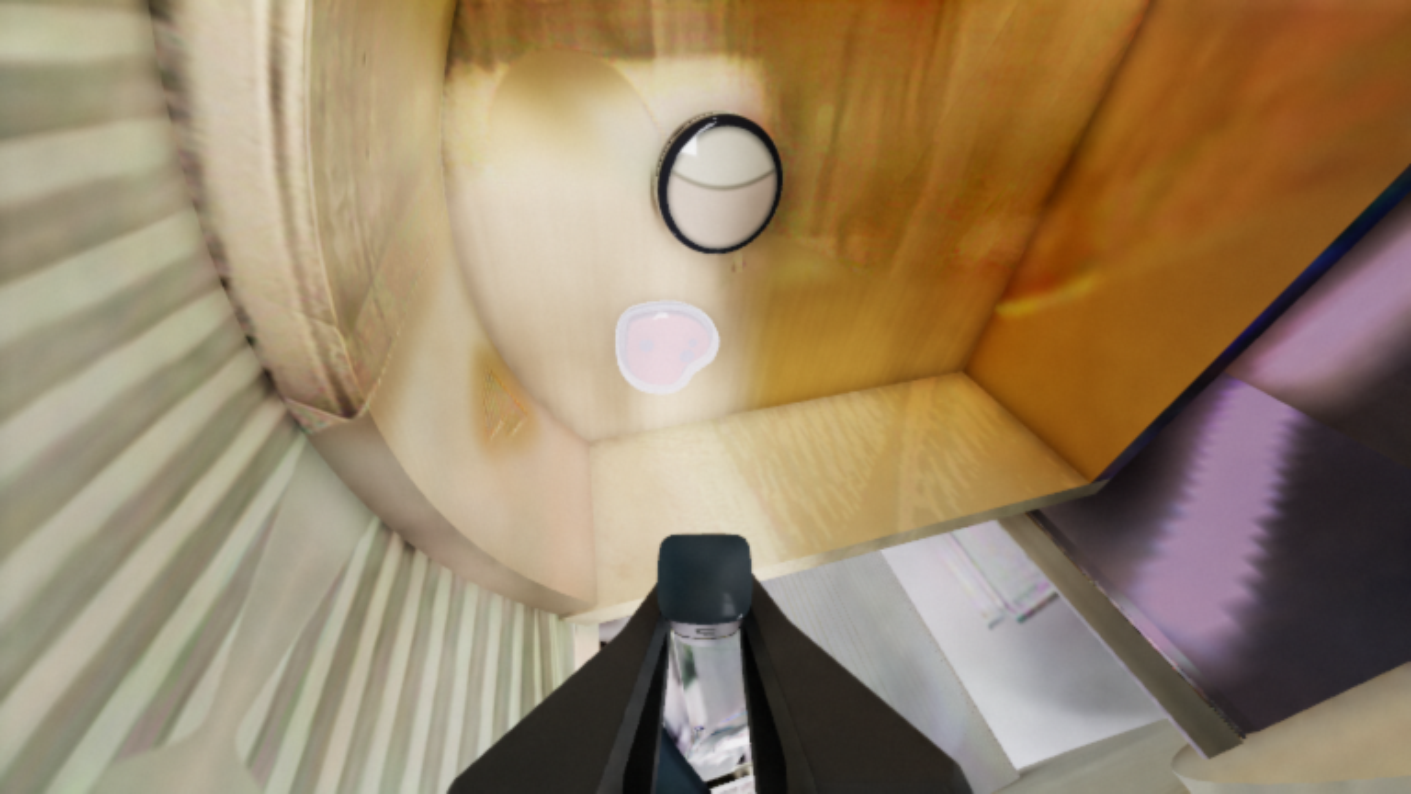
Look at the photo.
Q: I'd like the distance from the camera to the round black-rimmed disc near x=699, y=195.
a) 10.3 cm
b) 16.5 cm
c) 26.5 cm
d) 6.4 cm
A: b)
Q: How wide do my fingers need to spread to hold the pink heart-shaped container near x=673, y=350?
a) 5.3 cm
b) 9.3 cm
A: a)
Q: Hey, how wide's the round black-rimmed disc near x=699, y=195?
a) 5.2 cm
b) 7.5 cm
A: a)
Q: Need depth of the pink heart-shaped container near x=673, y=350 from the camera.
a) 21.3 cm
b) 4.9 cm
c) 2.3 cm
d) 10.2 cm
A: a)
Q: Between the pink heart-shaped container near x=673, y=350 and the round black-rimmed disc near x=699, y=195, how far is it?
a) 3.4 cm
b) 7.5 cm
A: b)
